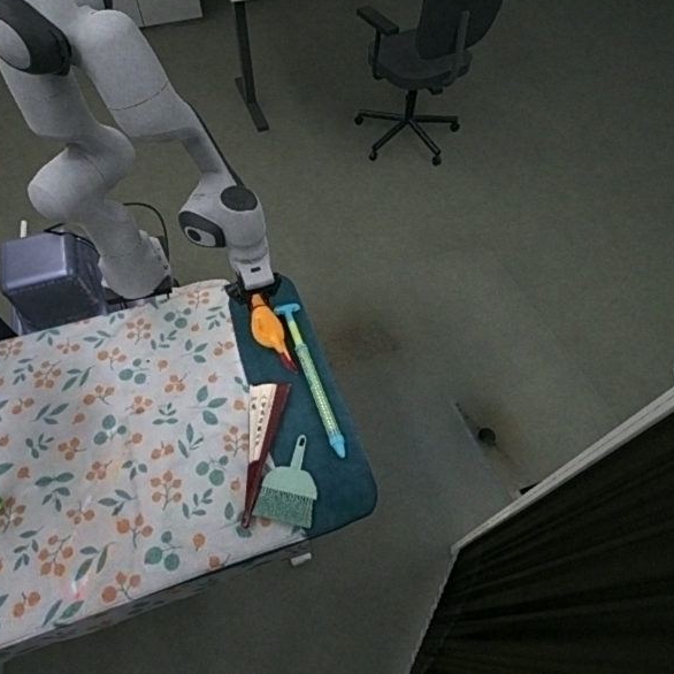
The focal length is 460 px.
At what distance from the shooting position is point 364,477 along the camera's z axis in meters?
0.98

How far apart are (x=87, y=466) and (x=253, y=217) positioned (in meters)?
0.64

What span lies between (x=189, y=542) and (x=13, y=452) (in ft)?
1.51

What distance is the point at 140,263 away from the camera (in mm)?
1164

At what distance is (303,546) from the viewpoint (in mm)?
946

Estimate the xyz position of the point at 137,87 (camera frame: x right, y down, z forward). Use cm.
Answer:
(-31.2, -38.5, 72.5)

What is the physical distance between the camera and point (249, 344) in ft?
3.83

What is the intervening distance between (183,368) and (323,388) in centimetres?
35.0

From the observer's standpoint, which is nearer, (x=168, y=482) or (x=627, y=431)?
(x=627, y=431)

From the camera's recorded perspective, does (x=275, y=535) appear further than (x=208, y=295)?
No

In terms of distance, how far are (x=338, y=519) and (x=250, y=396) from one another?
346 millimetres

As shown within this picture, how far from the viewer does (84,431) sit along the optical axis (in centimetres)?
101.9

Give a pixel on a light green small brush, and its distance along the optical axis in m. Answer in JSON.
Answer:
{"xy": [297, 514], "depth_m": 0.925}

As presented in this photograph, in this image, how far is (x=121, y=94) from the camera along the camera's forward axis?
0.73m

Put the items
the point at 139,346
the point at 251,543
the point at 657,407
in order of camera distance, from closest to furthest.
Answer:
the point at 657,407 → the point at 251,543 → the point at 139,346

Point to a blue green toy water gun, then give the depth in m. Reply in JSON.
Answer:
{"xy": [328, 415], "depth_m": 1.032}

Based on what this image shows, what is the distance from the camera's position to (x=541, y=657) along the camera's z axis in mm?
600

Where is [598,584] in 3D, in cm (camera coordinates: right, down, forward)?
(31.6, 30.2, 55.9)

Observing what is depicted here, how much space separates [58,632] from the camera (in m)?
0.82

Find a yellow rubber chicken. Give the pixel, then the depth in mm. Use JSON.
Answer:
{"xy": [262, 323], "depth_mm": 1107}
